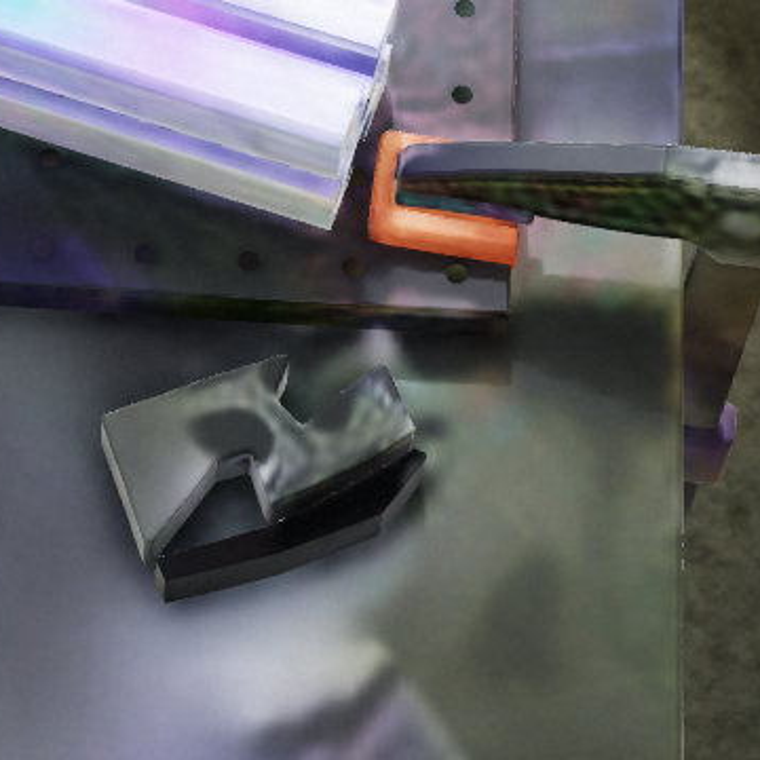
Measure longest side of the bracket seen at (235, 429). Give it in inches. Tell me briefly. Tip to tip, the bracket seen at (235, 429) measures about 2.8 inches.
Does the bracket seen at (235, 429) fit in 4 inches of space side to side? (Y/N) Y.
From this vantage point, how far off is the bracket seen at (235, 429)? Give it in inches. Tell me briefly. From the lens, the bracket seen at (235, 429) is about 33.2 inches away.
